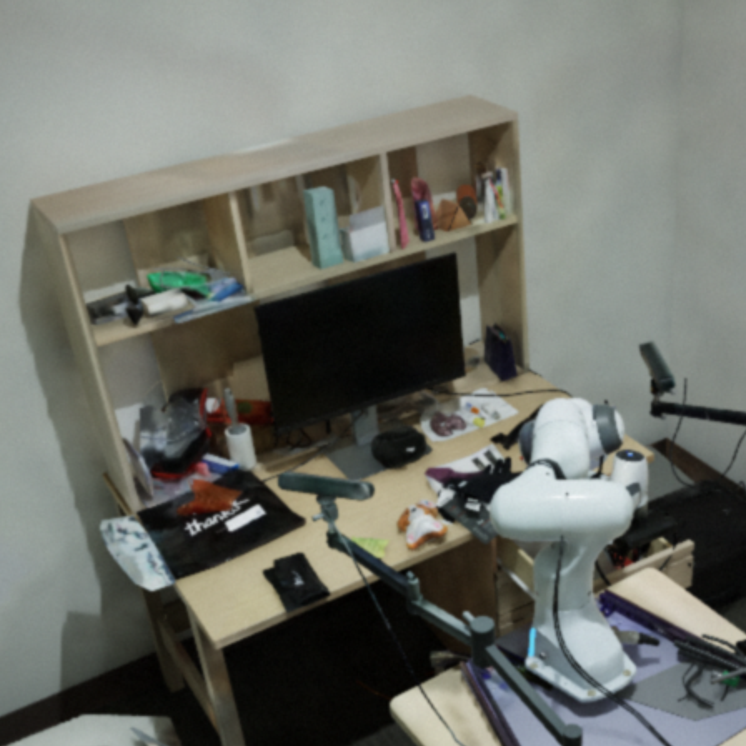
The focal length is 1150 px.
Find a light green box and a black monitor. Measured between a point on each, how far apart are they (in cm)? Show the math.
Light green box: at (327, 252), depth: about 289.2 cm
Black monitor: at (328, 353), depth: about 283.5 cm
Offset in the image plane: about 26.1 cm
Depth offset = 289.2 - 283.5 = 5.7 cm
Distance = sqrt(offset in the image plane^2 + depth offset^2) = sqrt(26.1^2 + 5.7^2) = 26.7 cm
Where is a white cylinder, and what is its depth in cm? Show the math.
Location: (232, 433)
Edges: (228, 388), (245, 471)
Span in pixels = sqrt((245 - 228)^2 + (471 - 388)^2) = 85 px
Actual span: about 22.9 cm
Depth = focal length * actual span / span in pixels = 1150 * 22.9 / 85 = 309.8 cm
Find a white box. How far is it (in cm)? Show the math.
Location: (370, 235)
Edges: (341, 241), (386, 228)
Span in pixels = sqrt((386 - 341)^2 + (241 - 228)^2) = 47 px
Actual span: about 12.0 cm
Depth = focal length * actual span / span in pixels = 1150 * 12.0 / 47 = 293.6 cm
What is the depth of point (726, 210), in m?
3.552
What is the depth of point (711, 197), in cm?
359.0
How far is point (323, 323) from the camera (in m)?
2.790
